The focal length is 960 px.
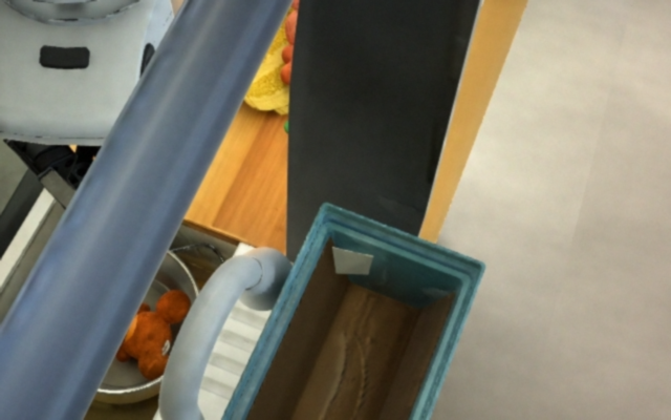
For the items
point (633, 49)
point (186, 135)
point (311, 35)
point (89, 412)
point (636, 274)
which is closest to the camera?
point (186, 135)

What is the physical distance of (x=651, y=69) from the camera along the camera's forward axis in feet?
4.96

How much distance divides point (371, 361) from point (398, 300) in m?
0.04

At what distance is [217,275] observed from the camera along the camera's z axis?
478mm

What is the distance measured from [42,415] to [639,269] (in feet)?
4.26

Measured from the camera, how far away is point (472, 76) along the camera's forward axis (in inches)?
31.32

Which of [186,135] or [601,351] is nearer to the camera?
[186,135]

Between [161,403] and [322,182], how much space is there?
0.574ft

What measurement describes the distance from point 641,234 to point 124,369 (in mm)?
876

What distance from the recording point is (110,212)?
0.17m

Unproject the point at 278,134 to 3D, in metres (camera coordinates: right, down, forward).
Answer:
(-0.045, -0.059, 0.762)

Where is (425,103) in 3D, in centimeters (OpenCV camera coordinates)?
(4.4, -5.2, 46.8)

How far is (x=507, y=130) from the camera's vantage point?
57.10 inches

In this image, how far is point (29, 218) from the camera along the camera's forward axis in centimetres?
73.5

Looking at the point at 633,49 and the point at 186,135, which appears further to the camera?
the point at 633,49

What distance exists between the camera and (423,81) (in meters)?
0.45

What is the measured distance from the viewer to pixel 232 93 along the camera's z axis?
187 millimetres

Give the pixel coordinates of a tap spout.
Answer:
[242, 274]
